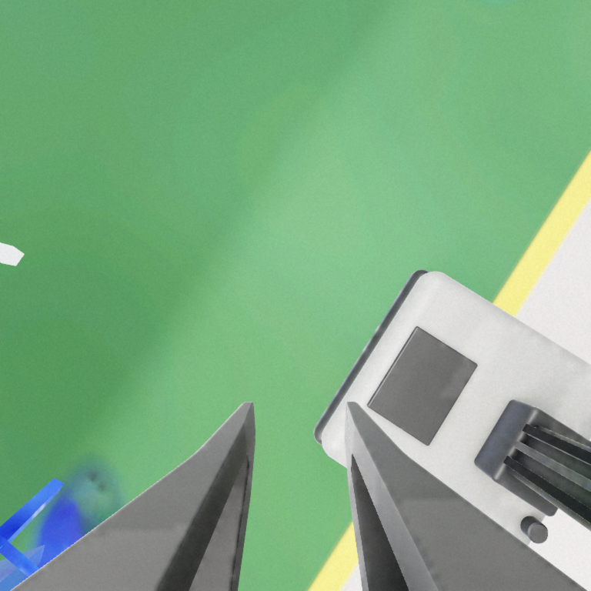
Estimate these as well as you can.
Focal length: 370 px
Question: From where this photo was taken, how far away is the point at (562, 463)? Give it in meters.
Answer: Its depth is about 0.571 meters.

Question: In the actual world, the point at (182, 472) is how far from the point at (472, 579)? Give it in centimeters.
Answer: The distance is about 4.9 centimeters.

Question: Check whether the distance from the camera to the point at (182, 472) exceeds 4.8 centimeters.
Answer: Yes.

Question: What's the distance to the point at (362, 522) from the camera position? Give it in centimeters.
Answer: Roughly 9.0 centimeters.

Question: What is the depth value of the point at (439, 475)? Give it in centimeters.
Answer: Roughly 75.3 centimeters from the viewpoint.

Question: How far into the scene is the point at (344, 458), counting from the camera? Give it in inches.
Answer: It's about 30.1 inches away.

